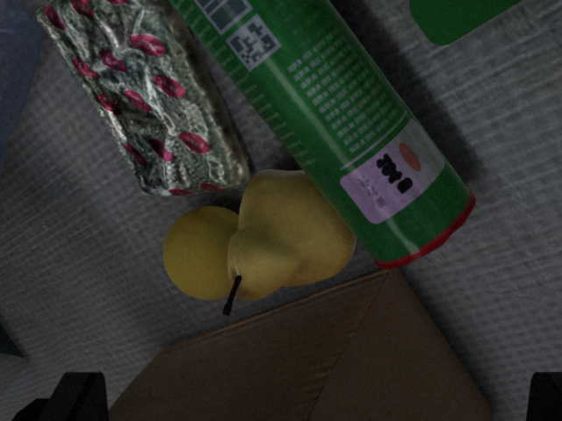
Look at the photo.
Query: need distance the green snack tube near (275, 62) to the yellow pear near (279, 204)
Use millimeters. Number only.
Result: 92
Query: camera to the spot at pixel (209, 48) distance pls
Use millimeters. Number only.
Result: 352
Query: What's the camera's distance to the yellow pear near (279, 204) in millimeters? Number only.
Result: 396
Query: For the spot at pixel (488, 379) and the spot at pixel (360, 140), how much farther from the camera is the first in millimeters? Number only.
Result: 135
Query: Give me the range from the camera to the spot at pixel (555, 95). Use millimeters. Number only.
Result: 347
